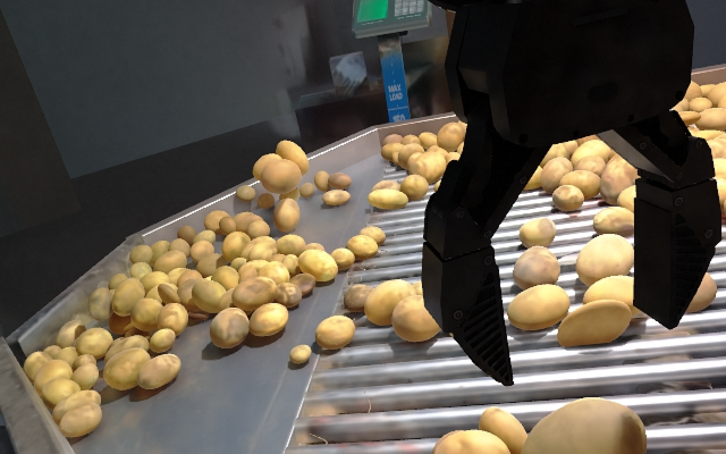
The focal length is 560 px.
Quick one: depth of the brown potato seen at column 537, row 271?
A: 21.3 inches B: 42.7 inches
A
Work out how far pixel column 508, row 310 is from the camera's viewpoint.
A: 19.9 inches B: 34.4 inches C: 59.4 inches D: 11.5 inches
A
distance camera the round potato seen at column 339, row 336
A: 21.1 inches B: 42.7 inches
A
Where along the depth axis is pixel column 244, row 190, counting from the camera?
A: 39.2 inches B: 18.1 inches C: 12.3 inches D: 26.6 inches
A
What distance is pixel column 184, row 216 from the camera at?
A: 58.5 inches B: 38.4 inches C: 25.2 inches
B
Tell which is farther away: pixel column 457, row 124 or pixel column 104, row 394.
A: pixel column 104, row 394 B: pixel column 457, row 124
B
Give the depth of pixel column 267, row 258 relative to the camera.
A: 97.1 inches B: 52.7 inches C: 179.0 inches D: 28.6 inches
D
Give me the direct distance from the round potato seen at column 339, row 336 to the brown potato seen at column 537, row 271.
A: 7.8 inches B: 4.3 inches
A
